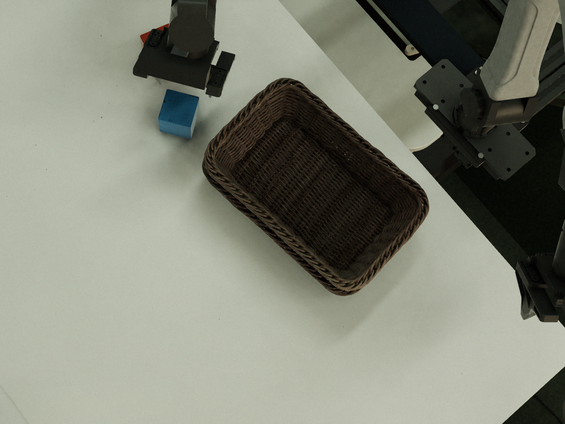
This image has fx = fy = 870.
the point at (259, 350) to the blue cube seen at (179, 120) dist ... 0.36 m.
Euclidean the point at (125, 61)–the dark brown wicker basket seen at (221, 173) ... 0.28 m.
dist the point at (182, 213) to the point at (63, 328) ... 0.24 m.
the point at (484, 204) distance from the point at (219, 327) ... 1.09 m.
